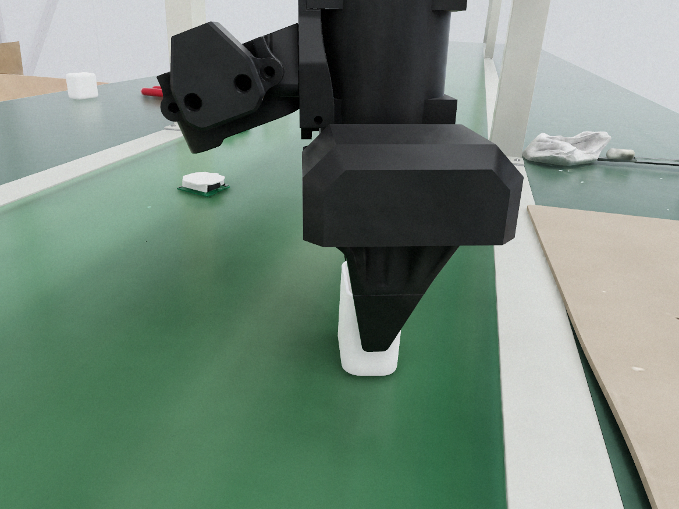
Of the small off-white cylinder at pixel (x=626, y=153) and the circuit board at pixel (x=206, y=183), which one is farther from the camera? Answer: the small off-white cylinder
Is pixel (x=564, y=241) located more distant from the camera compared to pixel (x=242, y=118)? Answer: yes
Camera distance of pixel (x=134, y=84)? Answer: 1.136 metres
